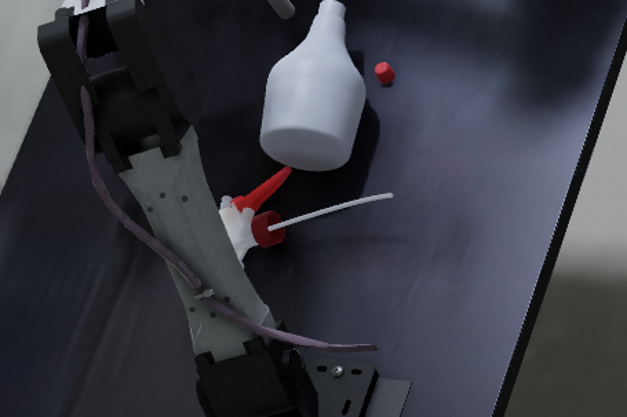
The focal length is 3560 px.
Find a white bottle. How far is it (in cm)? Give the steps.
Location: (319, 75)
Edges: (306, 170), (327, 0)
Span in pixels = sqrt((327 - 306)^2 + (170 - 0)^2) = 171 px
Physical span ≈ 16.2 cm
Distance = focal length * physical span / span in pixels = 3560 * 16.2 / 171 = 337.3 cm
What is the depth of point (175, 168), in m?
2.929
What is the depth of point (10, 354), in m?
3.316
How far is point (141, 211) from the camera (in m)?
3.340
